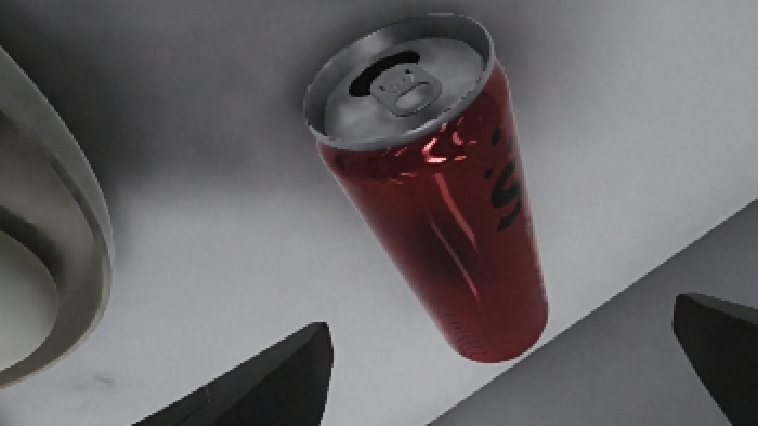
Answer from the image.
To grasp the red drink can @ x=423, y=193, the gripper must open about 51 mm.
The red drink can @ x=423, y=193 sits 115 mm from the camera.
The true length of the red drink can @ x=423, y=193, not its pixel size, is 143 mm.
